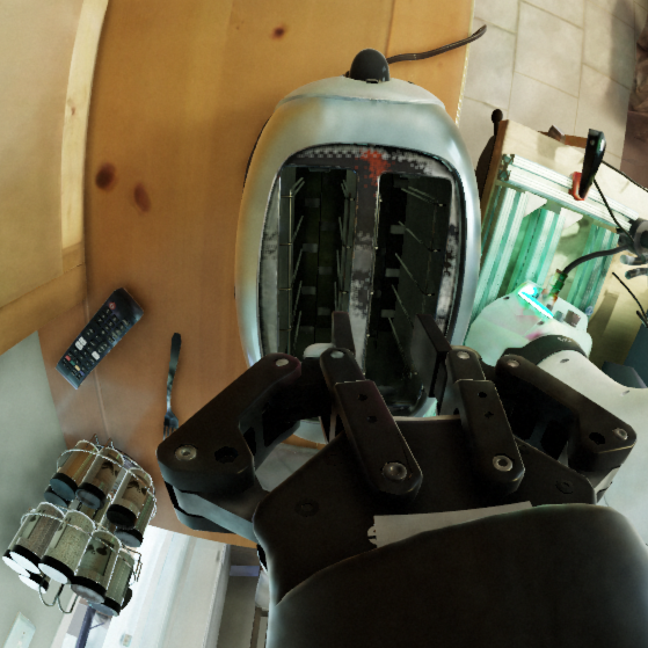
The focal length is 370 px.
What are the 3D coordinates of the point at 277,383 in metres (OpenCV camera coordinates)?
(-0.014, 0.018, 0.112)

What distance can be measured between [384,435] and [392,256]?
24.8 cm

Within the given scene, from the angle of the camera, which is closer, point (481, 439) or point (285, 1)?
point (481, 439)

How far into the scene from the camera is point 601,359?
1.946 ft

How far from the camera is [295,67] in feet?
0.965

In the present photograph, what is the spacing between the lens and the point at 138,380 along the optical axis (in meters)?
0.445

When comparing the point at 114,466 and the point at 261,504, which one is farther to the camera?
the point at 114,466

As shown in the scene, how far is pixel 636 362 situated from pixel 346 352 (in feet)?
2.447

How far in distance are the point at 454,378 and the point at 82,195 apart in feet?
1.367

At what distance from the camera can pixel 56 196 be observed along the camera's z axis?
29.3 centimetres

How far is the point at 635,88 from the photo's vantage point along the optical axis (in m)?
0.947

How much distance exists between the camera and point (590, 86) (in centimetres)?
98.2

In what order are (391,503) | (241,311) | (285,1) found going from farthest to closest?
(285,1) > (241,311) > (391,503)

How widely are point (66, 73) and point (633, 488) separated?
2.009ft

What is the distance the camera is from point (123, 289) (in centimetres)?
38.2

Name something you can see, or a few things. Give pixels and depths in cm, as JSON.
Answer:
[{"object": "black remote control", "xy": [94, 346], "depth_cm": 39.3}]

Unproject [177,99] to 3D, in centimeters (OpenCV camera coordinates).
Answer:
(-14.6, -22.1, 30.4)

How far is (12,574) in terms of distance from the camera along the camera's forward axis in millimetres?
319
